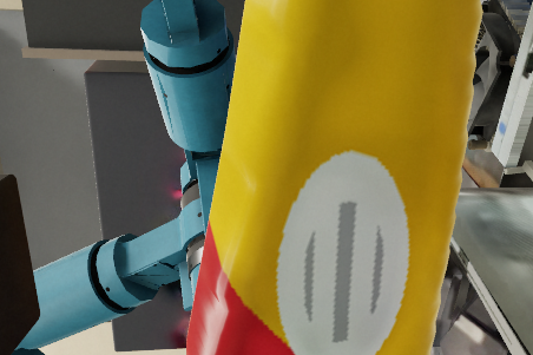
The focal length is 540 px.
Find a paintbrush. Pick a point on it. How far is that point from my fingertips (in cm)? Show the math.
Where the fingertips would meet: pixel (287, 251), depth ≈ 7.5 cm
Paintbrush: pixel (346, 198), depth ≈ 6.1 cm
Ahead = object depth − fingertip depth = 6.1 − 7.5 = -1.4 cm
Right of the fingertips ≈ 0.7 cm
Down from the fingertips ≈ -0.8 cm
Total distance = √(ahead² + right² + down²) = √((-1.4)² + 0.7² + (-0.8)²) = 1.8 cm
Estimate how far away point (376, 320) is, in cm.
7.0
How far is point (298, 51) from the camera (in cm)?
5.3
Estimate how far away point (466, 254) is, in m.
0.276
